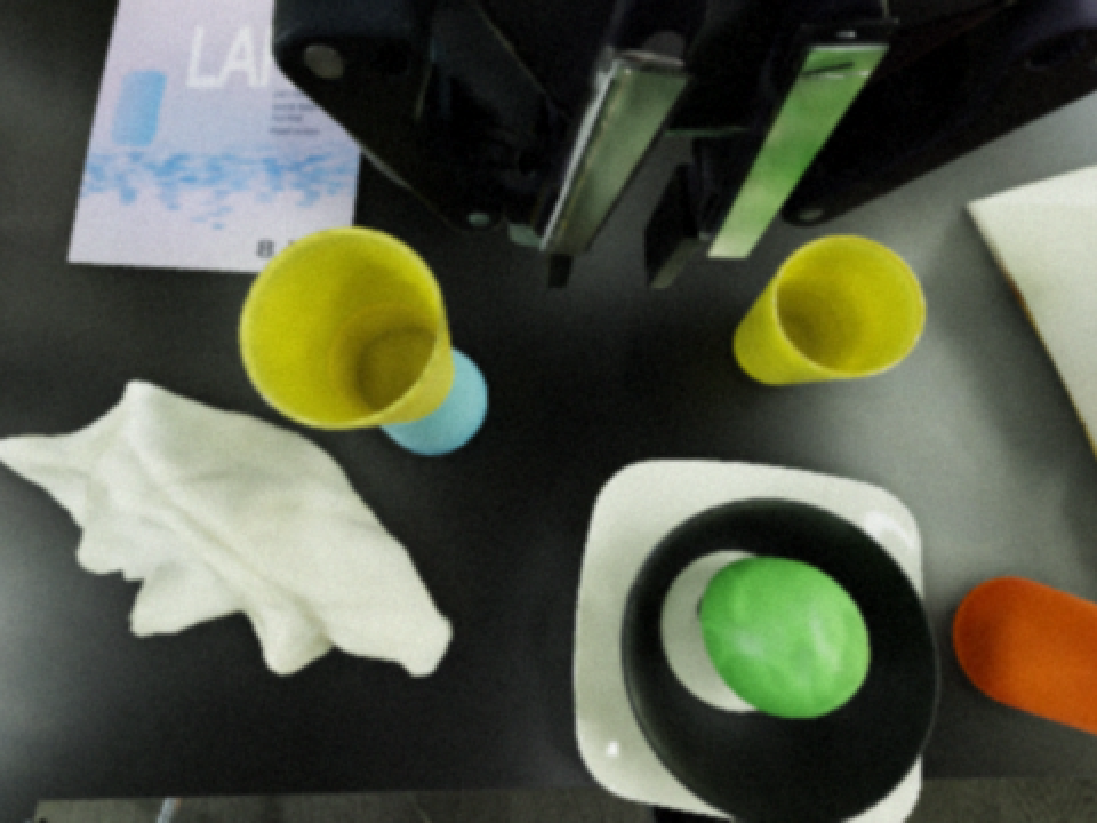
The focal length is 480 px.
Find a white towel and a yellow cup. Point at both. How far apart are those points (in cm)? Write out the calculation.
White towel: at (318, 561), depth ≈ 26.4 cm
Yellow cup: at (330, 323), depth ≈ 22.6 cm
Offset across the image ≈ 12.6 cm
Depth offset = 26.4 - 22.6 = 3.8 cm
Straight-line distance = sqrt(offset across the image^2 + depth offset^2) = sqrt(12.6^2 + 3.8^2) = 13.2 cm
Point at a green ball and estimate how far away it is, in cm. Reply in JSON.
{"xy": [817, 648], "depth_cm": 22.7}
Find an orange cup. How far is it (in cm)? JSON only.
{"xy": [1020, 645], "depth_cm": 26.6}
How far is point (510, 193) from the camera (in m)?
0.11
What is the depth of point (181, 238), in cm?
36.8
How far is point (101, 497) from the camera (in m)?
0.29
